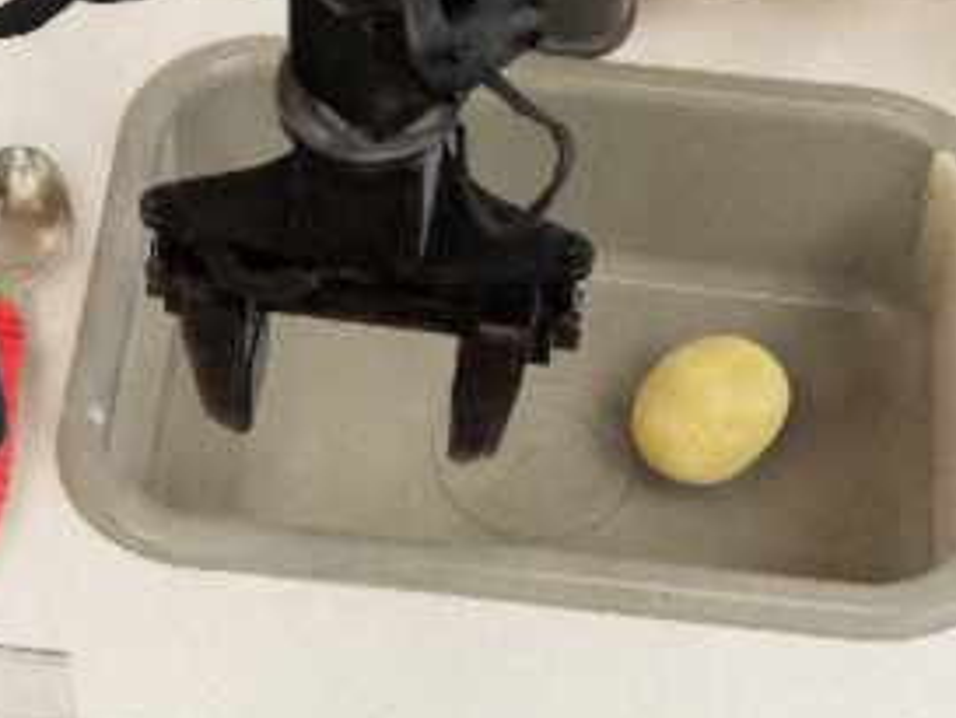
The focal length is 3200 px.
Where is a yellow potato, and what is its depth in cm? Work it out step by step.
Location: (716, 383)
Edges: (653, 465), (766, 352)
Size in the image = √((766 - 653)² + (465 - 352)²) = 160 px
True size ≈ 4.5 cm
Distance from the camera = focal length × true size / size in the image = 3200 × 4.5 / 160 = 90.0 cm
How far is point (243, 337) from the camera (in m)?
0.74
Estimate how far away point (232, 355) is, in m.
0.74
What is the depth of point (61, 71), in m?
0.92
